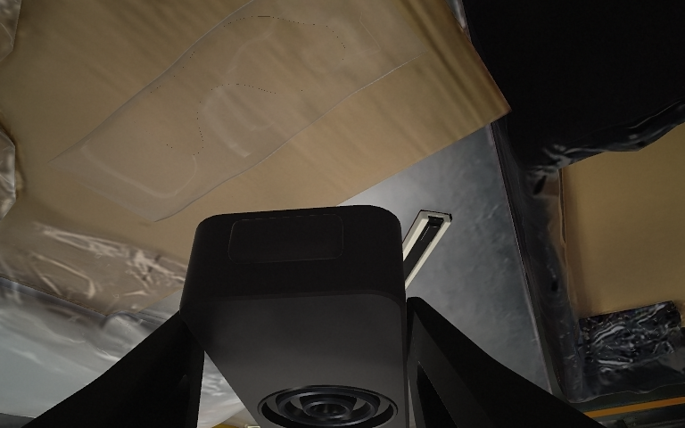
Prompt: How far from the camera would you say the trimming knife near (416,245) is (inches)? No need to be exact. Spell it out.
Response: Thirteen inches.

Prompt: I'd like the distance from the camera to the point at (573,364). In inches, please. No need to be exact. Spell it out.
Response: Twenty-five inches.

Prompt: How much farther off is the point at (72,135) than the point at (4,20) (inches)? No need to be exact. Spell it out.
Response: Two inches.

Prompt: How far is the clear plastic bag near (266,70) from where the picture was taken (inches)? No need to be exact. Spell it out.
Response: Eight inches.

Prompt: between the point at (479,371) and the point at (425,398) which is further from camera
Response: The point at (425,398).

